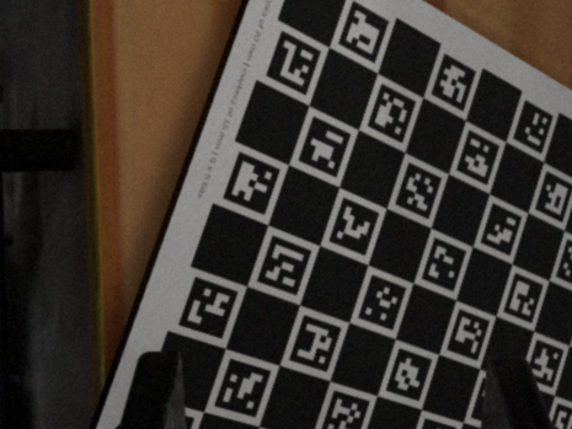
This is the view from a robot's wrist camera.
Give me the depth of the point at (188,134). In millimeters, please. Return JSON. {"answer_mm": 281}
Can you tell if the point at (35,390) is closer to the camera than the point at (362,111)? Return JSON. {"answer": false}
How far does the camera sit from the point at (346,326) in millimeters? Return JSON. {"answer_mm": 302}
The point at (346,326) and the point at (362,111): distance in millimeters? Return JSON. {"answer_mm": 71}
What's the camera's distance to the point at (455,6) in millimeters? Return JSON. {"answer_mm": 328}
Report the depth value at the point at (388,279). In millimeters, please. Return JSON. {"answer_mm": 309}
